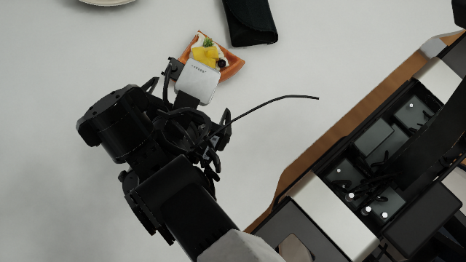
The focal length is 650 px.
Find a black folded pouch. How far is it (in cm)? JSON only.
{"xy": [256, 29], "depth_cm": 94.6}
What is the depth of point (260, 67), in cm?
97.5
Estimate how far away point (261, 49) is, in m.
0.981
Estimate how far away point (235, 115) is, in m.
0.958
